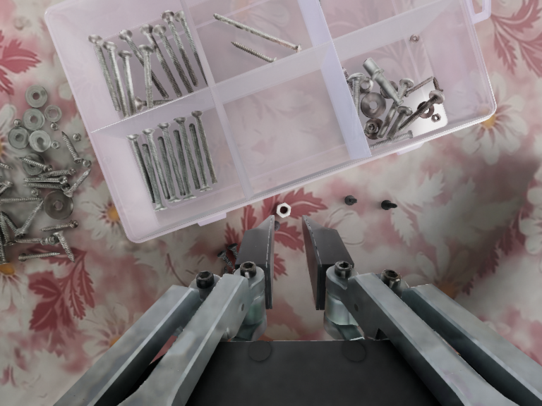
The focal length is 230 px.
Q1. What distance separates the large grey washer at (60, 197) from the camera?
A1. 0.179 m.

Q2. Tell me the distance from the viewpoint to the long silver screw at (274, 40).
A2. 0.167 m.

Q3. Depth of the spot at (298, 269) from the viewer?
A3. 0.181 m.

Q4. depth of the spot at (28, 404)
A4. 0.190 m.

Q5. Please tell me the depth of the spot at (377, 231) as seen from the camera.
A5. 0.178 m.

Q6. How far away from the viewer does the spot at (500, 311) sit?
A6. 0.179 m.

